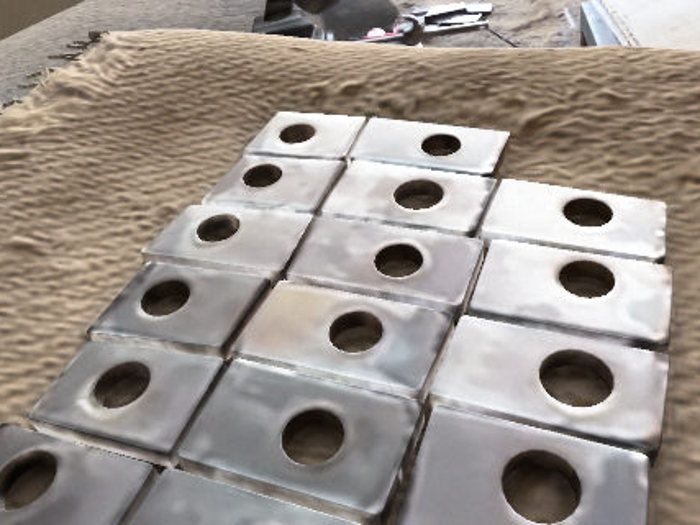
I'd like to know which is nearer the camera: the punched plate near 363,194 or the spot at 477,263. the spot at 477,263
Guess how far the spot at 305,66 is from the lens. 22.3 cm
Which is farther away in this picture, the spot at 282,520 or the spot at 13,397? the spot at 13,397
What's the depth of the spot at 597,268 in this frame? 14.0 cm
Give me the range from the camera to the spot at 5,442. 12.2 cm
